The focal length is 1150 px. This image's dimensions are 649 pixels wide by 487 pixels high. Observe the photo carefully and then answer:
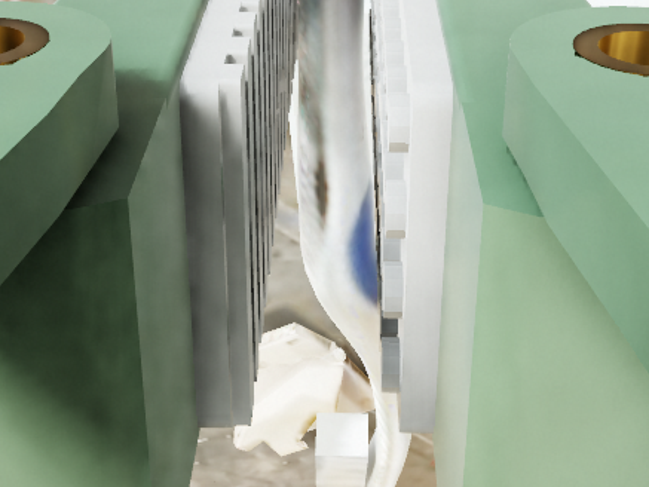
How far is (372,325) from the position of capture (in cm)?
16.1

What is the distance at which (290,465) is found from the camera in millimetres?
392

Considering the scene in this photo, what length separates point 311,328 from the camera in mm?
336

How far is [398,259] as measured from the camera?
0.221 feet

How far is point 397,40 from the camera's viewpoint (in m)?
0.066

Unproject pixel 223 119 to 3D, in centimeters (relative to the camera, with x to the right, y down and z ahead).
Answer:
(-0.5, -0.6, 5.8)

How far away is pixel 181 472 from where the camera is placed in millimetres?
61

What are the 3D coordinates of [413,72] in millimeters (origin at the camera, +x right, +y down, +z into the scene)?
(5, -9, 58)

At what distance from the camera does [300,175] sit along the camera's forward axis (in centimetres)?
14.1

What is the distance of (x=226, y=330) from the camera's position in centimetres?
6.3

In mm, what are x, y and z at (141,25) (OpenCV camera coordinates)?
(-10, -12, 61)

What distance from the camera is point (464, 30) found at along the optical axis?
61mm
